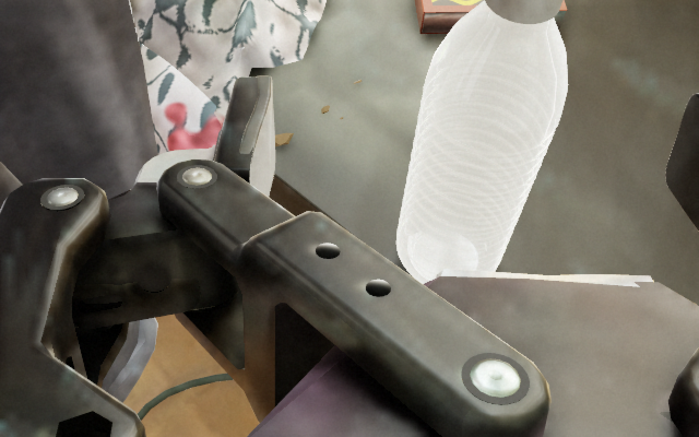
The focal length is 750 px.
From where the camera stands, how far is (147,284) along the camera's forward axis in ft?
0.374

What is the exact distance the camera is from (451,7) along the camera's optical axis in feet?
1.750

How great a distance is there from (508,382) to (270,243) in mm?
34

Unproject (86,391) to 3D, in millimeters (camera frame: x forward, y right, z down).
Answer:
(78, -27, 18)

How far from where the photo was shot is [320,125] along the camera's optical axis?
1.612 feet

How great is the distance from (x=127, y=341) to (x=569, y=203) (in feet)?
1.081

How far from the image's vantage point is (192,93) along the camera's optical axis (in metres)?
0.484

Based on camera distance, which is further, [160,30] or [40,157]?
[160,30]

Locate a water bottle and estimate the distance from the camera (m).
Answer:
(490,93), 0.293 m

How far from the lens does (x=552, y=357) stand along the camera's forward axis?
8.8cm

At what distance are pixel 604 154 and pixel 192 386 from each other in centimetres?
55.1

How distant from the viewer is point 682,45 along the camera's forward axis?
553 millimetres

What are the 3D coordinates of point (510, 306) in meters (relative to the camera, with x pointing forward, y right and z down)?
(0.097, 0.021, 0.011)

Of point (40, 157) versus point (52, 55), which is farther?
point (40, 157)

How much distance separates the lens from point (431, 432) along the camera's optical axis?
0.255 ft

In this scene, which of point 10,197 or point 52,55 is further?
point 52,55

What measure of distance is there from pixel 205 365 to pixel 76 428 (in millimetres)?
823

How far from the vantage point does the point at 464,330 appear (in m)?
0.081
